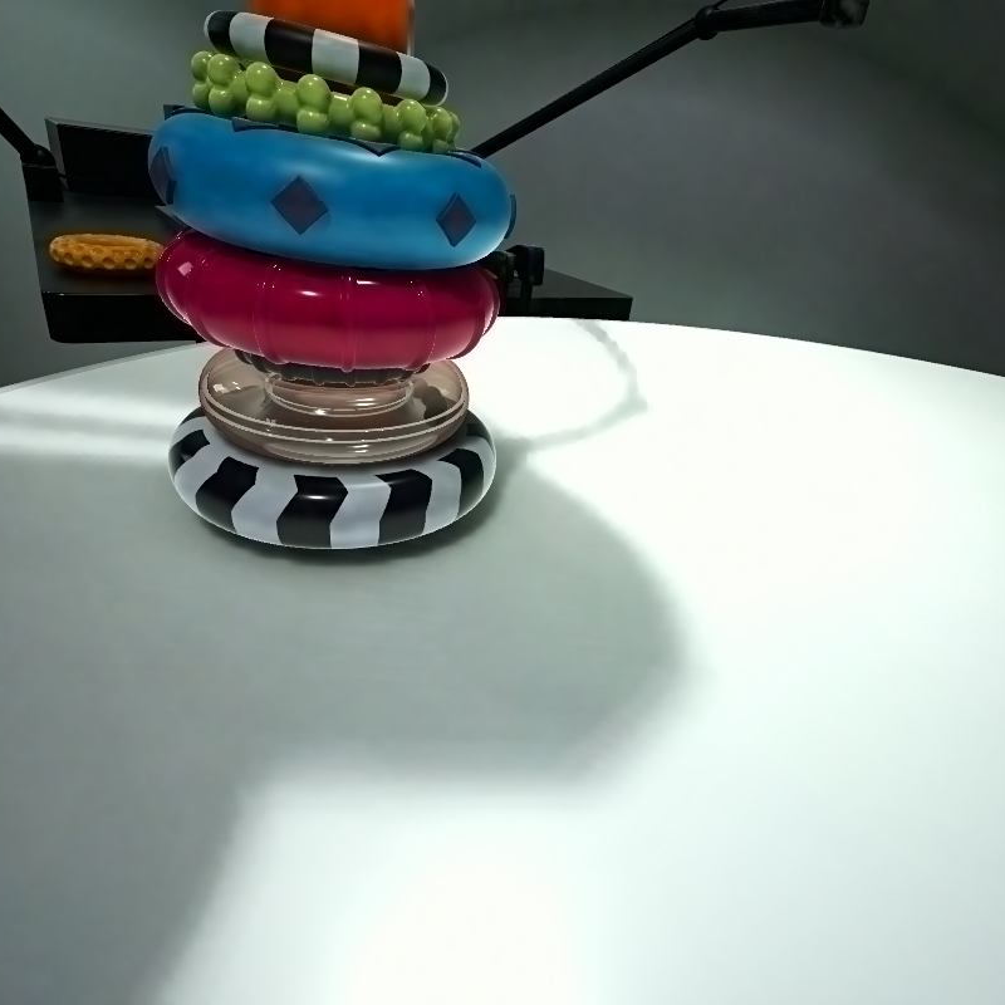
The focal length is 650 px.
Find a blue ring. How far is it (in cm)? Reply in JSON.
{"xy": [467, 220], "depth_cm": 16.0}
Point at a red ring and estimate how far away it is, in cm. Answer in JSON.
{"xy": [436, 320], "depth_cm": 16.9}
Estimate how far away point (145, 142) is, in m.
1.050
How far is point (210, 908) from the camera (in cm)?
10.4
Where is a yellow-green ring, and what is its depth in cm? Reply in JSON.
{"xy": [226, 76], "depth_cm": 14.9}
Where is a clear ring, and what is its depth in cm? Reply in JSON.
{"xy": [241, 406], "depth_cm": 17.8}
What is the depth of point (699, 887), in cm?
11.7
